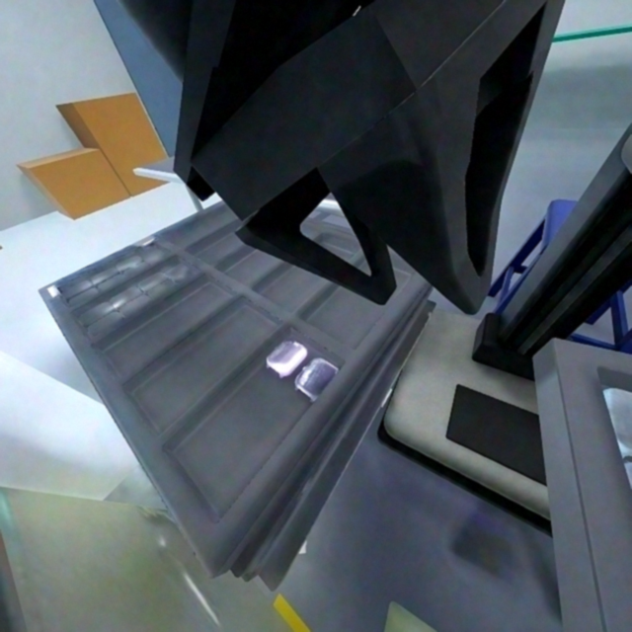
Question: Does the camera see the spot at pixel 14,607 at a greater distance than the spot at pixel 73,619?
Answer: No

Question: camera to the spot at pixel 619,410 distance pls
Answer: The spot at pixel 619,410 is at a depth of 6 in.

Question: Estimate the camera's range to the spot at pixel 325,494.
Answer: The depth at the spot at pixel 325,494 is 10 in.

